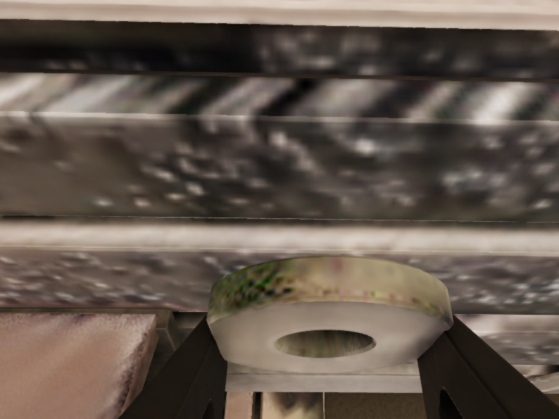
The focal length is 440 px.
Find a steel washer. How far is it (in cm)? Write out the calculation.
Location: (370, 307)
Endpoints: (207, 313), (451, 313)
Size in pixels = 451 - 207 = 244 px
Actual size: about 3.8 cm
Depth = focal length * actual size / size in pixels = 440 * 3.8 / 244 = 6.9 cm
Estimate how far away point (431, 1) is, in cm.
7.6
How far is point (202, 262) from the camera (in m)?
0.132
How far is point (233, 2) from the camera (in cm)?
7.5
